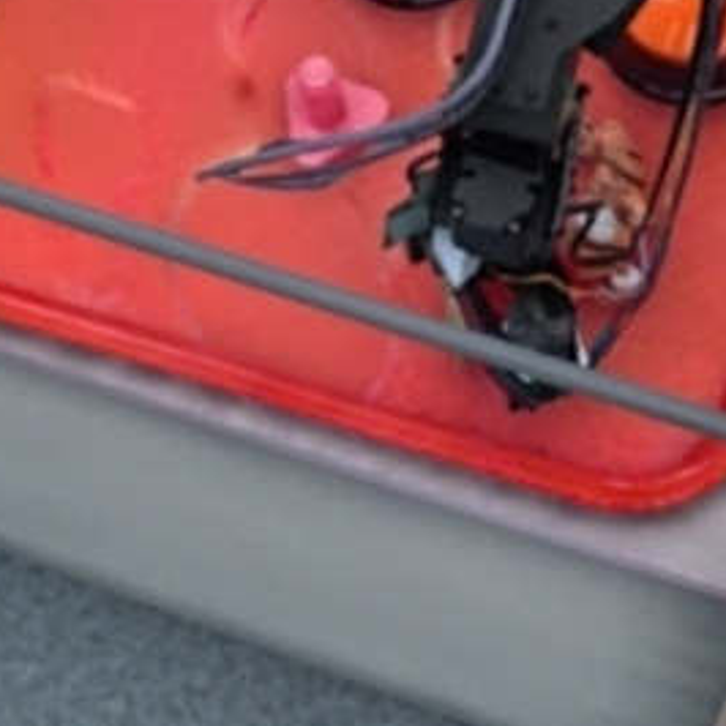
In three-dimensional space, how far apart are the surface at 146,394 and the surface at 36,260, in millimetres? The distance from the surface at 146,394 to the surface at 36,260 is 81 mm.
Tell me: the surface at 342,719 or the surface at 36,260, which is nearer the camera? Comparing the surface at 342,719 and the surface at 36,260, the smaller distance from the camera belongs to the surface at 36,260.
Which is further into the scene, the surface at 481,536 or the surface at 495,135? Measured from the camera, the farther of the surface at 481,536 and the surface at 495,135 is the surface at 481,536.
Give me the depth of the surface at 637,552. [millimetres] The depth of the surface at 637,552 is 918 mm.
In the actual world, the surface at 637,552 is how far from the surface at 495,135, in millimetres? distance from the surface at 637,552 to the surface at 495,135 is roughly 249 mm
